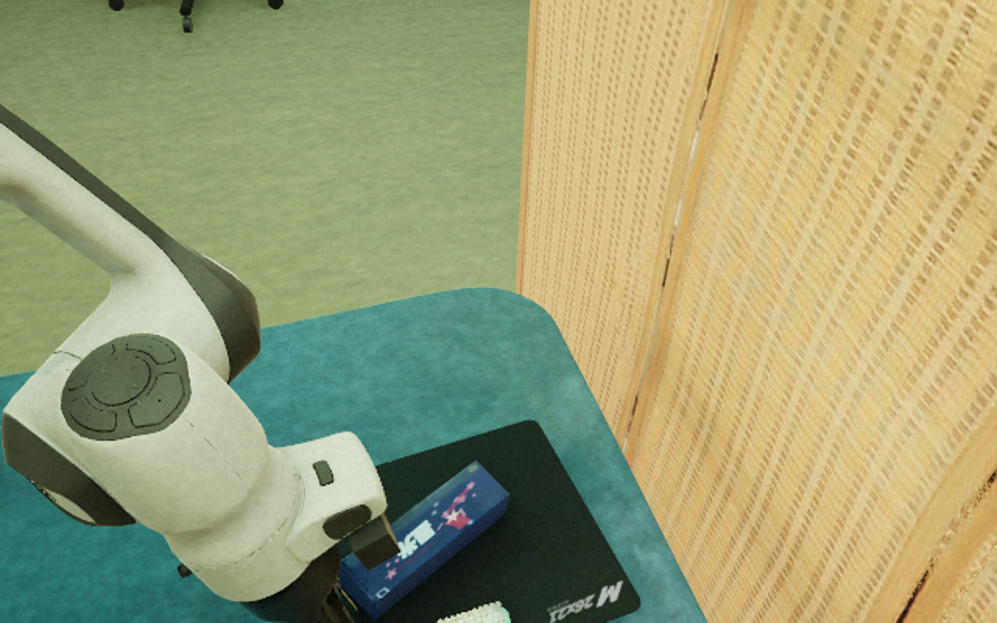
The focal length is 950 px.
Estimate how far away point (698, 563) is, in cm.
115.4
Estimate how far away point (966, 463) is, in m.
0.662
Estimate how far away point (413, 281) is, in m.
2.372
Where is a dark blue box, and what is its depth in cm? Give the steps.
Position in the image: (422, 525)
Opposite edges: (351, 596), (493, 479)
Apparent size = sqrt((493 - 351)^2 + (596 - 479)^2) = 184 px
Real size ≈ 16.9 cm
Depth = focal length * real size / apparent size = 950 * 16.9 / 184 = 87.3 cm
